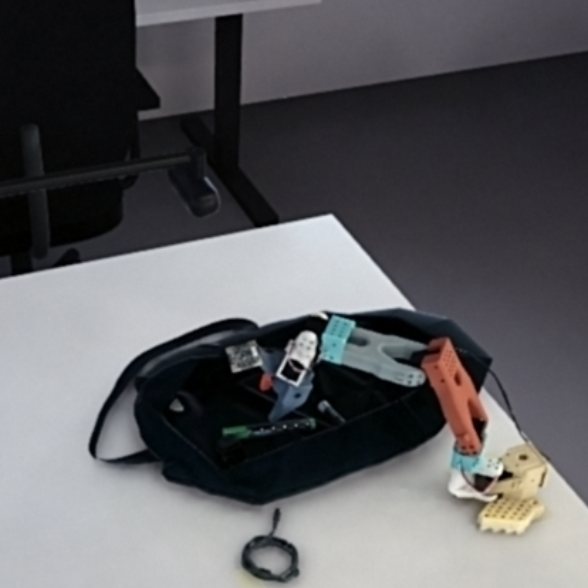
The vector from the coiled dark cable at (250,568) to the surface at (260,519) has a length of nine centimetres.
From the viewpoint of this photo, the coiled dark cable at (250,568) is one hundred twenty-nine centimetres away.
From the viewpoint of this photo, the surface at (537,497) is one hundred forty-three centimetres away.
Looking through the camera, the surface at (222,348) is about one hundred fifty-six centimetres away.
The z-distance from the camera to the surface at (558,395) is two hundred seventy-seven centimetres.
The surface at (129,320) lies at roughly one hundred sixty-nine centimetres from the camera.
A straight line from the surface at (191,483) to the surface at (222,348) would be twenty-four centimetres long.
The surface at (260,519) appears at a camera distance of one hundred thirty-seven centimetres.
